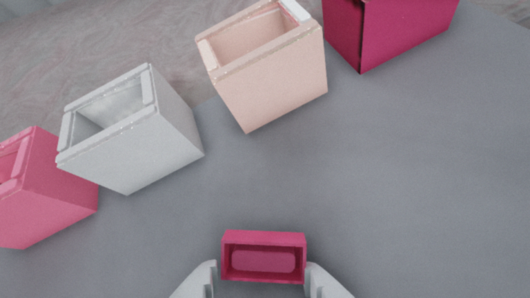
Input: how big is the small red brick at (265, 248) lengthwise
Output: 1.3 inches
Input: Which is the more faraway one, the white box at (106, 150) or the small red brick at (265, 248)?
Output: The white box
